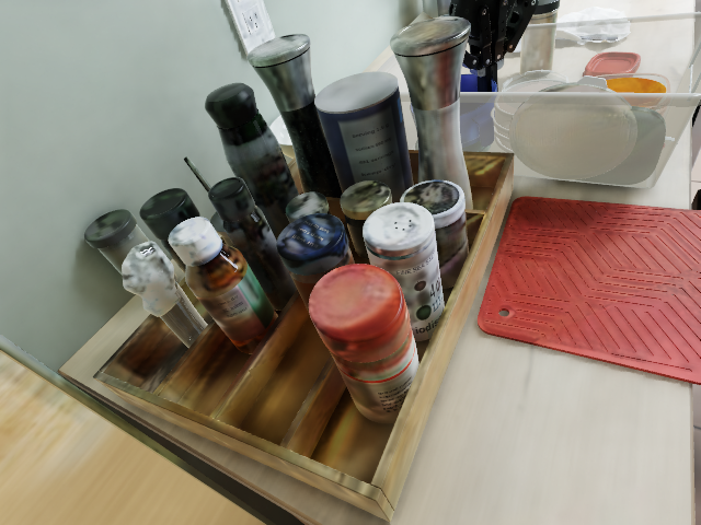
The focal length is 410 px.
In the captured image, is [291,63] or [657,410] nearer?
[657,410]

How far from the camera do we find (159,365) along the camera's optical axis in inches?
15.08

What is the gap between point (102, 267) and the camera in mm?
462

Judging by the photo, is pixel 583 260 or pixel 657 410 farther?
pixel 583 260

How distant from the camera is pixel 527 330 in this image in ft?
1.118

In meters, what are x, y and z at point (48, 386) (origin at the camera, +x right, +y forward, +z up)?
(-1.232, 1.668, -0.507)

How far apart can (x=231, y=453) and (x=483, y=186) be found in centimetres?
38.1

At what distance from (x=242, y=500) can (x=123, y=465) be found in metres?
0.814

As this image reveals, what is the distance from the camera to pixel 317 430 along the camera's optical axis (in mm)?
308

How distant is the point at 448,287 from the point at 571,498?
184 mm

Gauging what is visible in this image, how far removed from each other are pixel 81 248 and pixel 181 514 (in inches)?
42.60

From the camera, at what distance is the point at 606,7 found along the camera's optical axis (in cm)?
77.5

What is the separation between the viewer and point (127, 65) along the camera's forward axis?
1.449 ft

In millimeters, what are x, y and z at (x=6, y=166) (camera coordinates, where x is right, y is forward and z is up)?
(-312, 370, 87)

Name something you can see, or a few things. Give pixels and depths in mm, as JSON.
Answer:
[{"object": "spice jar", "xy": [370, 319], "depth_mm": 241}, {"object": "sauce bottle", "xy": [241, 313], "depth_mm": 327}, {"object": "red mat", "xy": [610, 268], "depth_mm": 365}]

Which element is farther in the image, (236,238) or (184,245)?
(236,238)

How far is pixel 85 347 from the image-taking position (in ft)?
1.500

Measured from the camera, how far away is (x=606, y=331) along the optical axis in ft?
1.066
